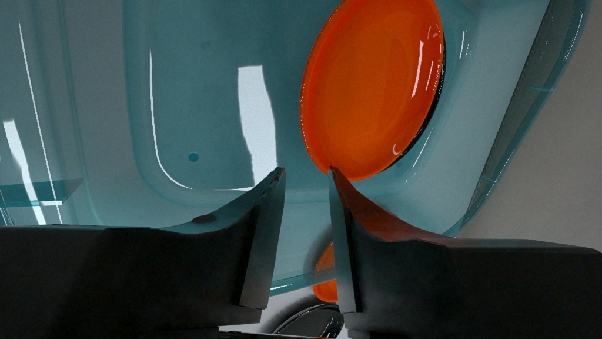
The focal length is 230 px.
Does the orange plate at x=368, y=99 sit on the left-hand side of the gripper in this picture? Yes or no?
no

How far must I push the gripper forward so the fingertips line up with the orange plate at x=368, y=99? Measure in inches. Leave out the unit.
3.2

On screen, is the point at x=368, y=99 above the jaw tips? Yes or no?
yes

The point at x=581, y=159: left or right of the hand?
right

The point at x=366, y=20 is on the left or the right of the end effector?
right

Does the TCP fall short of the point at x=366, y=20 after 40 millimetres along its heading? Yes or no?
yes

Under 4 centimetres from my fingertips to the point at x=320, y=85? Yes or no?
no

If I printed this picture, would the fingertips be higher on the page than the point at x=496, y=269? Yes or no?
yes

